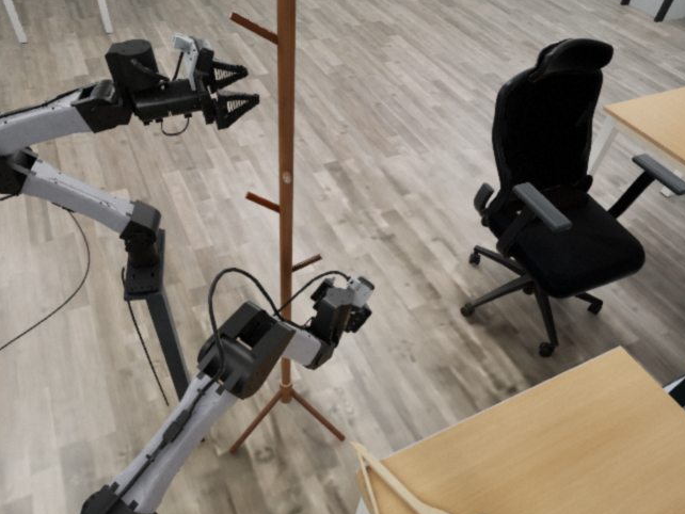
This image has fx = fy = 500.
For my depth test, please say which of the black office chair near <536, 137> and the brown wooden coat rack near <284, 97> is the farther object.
The more distant is the black office chair.
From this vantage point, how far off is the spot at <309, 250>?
2.56 m, roughly.
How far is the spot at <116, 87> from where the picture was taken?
0.84 m from the camera.
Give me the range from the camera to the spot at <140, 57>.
It's 0.80 m away.
